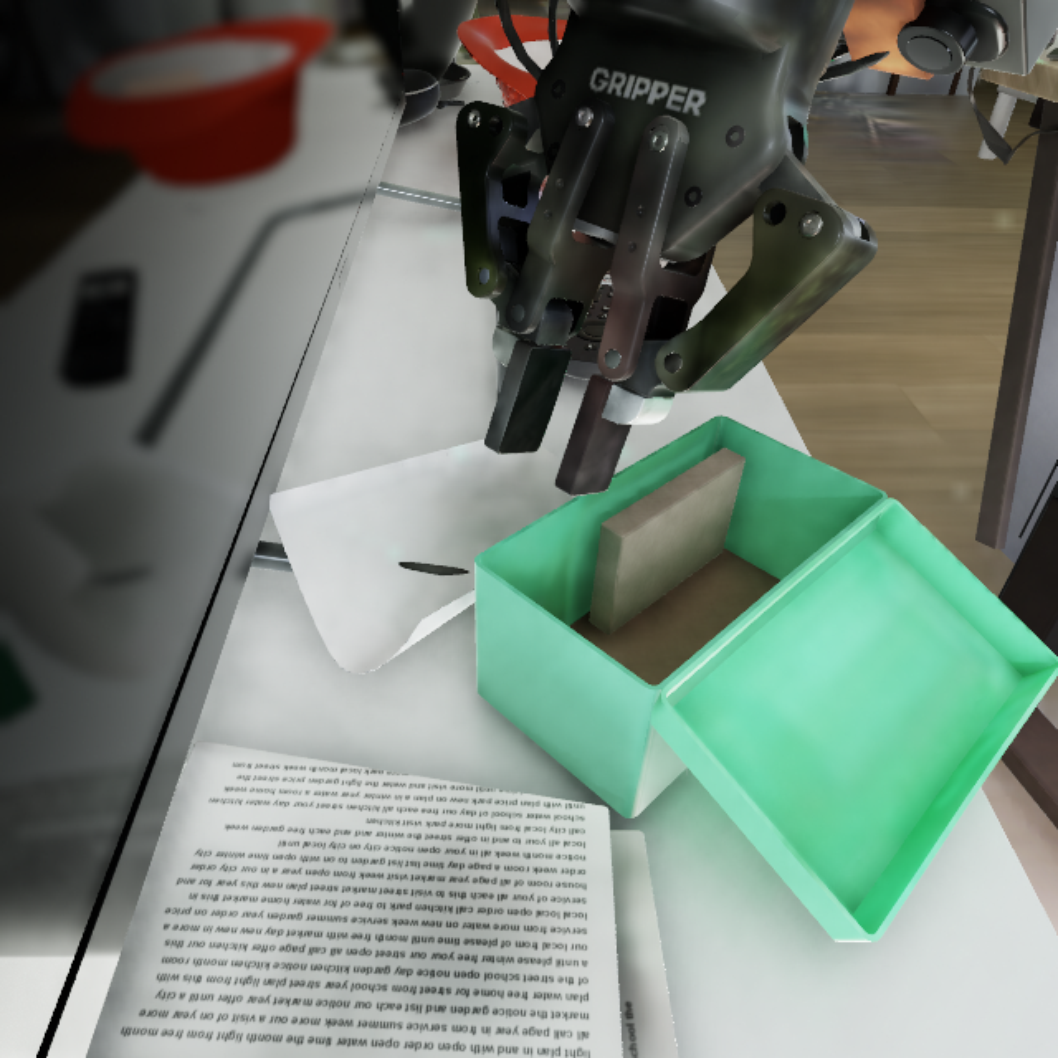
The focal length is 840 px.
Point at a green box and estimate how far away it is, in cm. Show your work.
Location: (766, 650)
Edge pixels: (545, 514), (971, 801)
Apparent size = sqrt((971 - 545)^2 + (801 - 514)^2) = 514 px
Physical size: about 15.9 cm
Distance = focal length * physical size / apparent size = 840 * 15.9 / 514 = 26.0 cm
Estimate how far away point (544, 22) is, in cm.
85.3
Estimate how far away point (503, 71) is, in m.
0.733
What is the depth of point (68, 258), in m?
0.178
